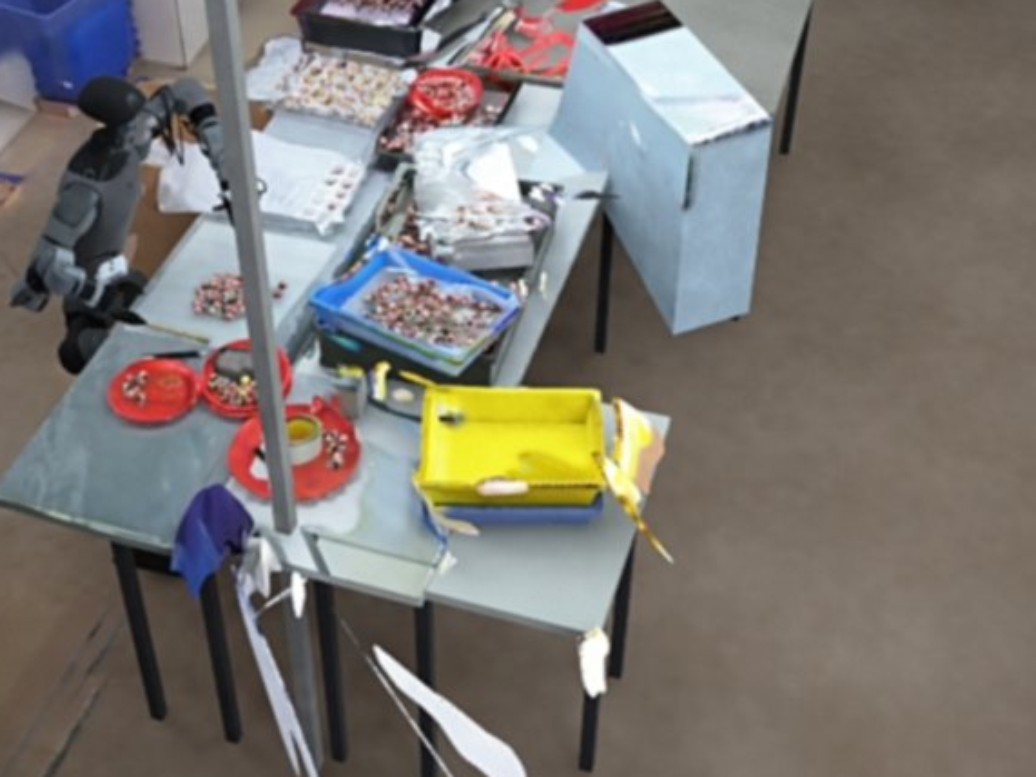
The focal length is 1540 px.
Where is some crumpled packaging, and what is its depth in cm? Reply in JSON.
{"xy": [432, 186], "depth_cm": 330.0}
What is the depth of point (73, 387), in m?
3.201
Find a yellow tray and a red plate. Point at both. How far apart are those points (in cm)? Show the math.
Yellow tray: at (527, 432), depth ≈ 294.8 cm
Red plate: at (173, 387), depth ≈ 317.9 cm
Gap in the image plane ≈ 70.5 cm
Depth gap = 317.9 - 294.8 = 23.1 cm
Straight-line distance = √(gap in the image plane² + depth gap²) = √(70.5² + 23.1²) = 74.2 cm
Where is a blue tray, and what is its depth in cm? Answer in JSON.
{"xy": [441, 338], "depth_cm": 303.4}
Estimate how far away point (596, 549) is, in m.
2.784
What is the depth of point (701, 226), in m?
3.395
